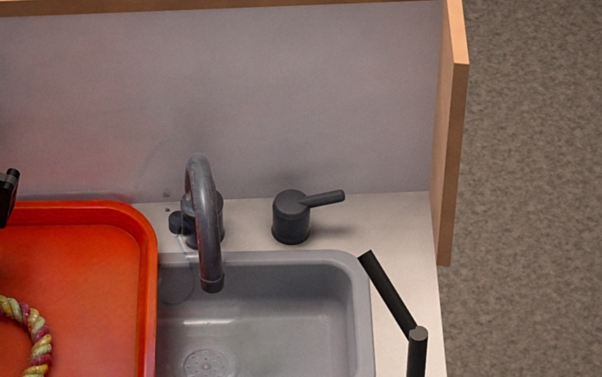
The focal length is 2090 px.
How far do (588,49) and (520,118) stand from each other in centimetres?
18.6

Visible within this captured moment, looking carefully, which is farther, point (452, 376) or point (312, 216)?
point (452, 376)

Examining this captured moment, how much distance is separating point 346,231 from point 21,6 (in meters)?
0.393

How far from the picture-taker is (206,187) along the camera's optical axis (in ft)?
6.052

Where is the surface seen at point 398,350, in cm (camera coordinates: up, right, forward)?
(-14.8, 8.9, 190.0)

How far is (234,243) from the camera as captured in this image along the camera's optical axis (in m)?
1.984

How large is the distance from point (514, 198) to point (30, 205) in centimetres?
117.1

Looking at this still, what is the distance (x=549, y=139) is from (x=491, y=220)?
0.184 metres

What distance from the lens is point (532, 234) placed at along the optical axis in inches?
116.75

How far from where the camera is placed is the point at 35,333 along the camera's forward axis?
1886 millimetres

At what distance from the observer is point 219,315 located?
199.7 centimetres

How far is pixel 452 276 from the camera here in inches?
114.71

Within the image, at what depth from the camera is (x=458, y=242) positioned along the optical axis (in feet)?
9.693

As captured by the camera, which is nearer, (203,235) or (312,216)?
(203,235)

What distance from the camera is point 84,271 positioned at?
1952mm

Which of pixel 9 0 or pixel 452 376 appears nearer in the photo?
pixel 9 0

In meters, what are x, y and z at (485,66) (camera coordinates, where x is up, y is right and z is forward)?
(0.187, 0.282, 3.190)
